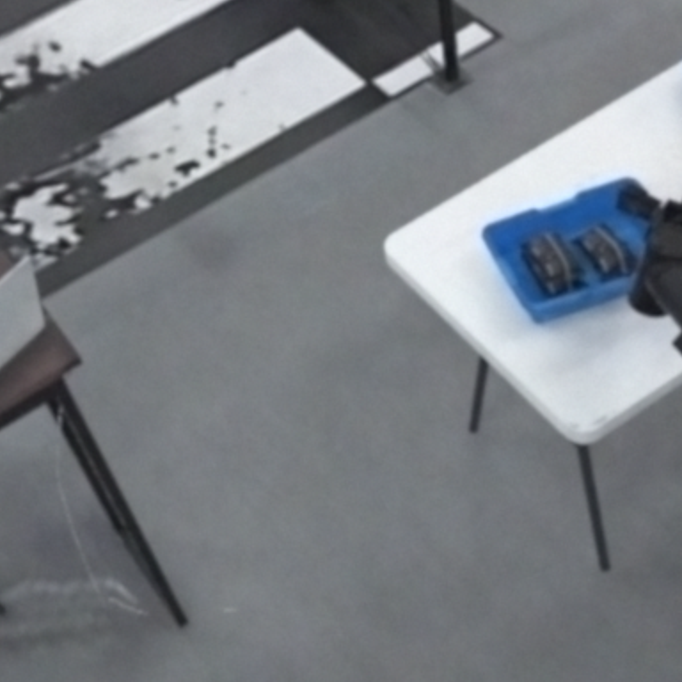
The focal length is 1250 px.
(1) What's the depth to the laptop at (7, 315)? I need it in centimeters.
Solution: 204
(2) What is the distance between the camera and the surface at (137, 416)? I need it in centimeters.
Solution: 325
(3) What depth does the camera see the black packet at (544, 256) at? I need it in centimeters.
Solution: 230
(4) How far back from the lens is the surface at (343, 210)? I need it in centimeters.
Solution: 363
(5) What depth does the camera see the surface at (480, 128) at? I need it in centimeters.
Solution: 377
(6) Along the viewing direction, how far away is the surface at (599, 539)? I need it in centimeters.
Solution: 270
